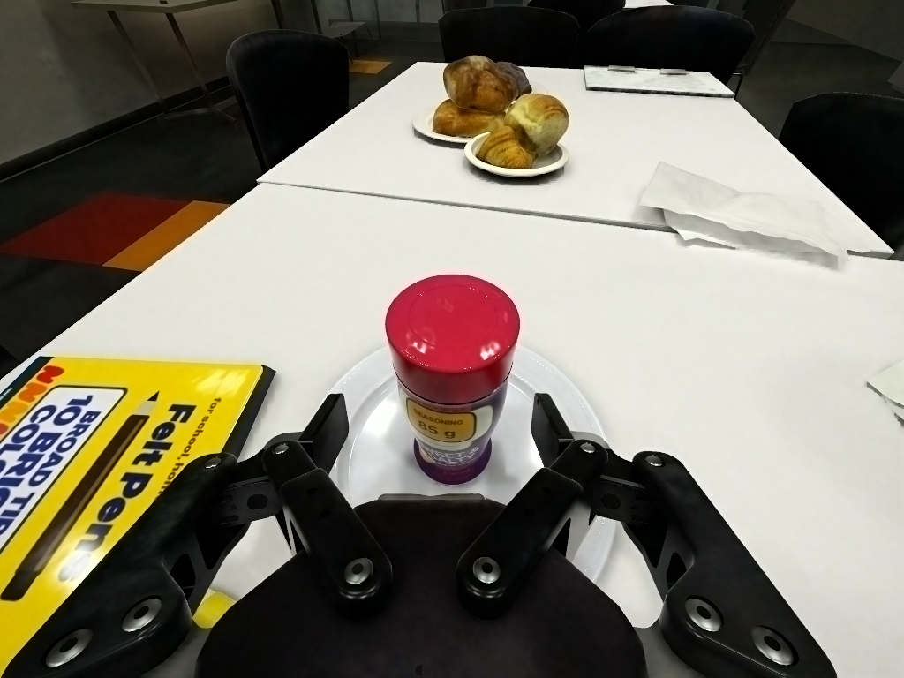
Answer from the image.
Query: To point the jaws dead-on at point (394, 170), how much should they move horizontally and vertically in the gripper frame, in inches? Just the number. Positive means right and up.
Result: -3.0, 5.8
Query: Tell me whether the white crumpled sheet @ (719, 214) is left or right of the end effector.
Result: right
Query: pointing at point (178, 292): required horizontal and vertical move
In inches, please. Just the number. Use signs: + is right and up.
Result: -9.8, 0.7
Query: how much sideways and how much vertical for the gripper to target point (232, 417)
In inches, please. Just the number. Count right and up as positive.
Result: -5.2, -1.3
